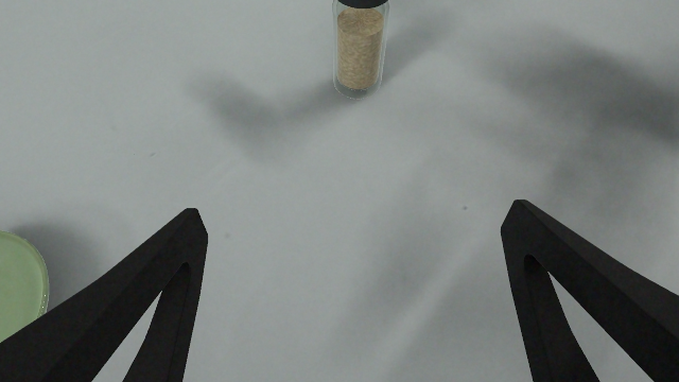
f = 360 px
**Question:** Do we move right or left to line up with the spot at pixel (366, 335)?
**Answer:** right

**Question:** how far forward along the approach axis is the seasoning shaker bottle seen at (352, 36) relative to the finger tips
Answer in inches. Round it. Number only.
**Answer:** 7

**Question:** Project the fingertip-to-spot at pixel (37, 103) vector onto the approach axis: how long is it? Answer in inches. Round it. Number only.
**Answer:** 7

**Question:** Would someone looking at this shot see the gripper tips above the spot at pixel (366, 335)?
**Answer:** yes

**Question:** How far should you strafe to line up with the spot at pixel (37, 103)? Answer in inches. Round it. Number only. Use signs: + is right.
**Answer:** -10

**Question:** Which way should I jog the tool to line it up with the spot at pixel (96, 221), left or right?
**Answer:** left

